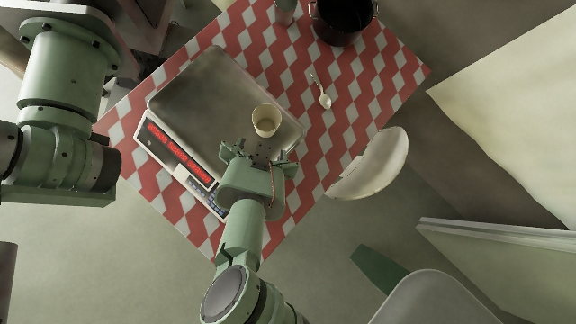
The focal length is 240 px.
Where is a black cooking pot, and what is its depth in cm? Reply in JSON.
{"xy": [330, 22], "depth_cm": 79.1}
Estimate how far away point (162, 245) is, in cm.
134.1
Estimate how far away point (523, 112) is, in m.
0.753
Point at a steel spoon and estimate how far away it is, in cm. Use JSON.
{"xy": [325, 101], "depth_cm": 75.6}
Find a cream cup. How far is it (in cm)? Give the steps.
Pixel: (271, 119)
Endpoints: (266, 103), (266, 137)
Span in the image = 137 - 103 = 34 px
Real span: about 8.0 cm
Depth = focal length * real span / span in the image = 240 * 8.0 / 34 = 56.5 cm
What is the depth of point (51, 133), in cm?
34.7
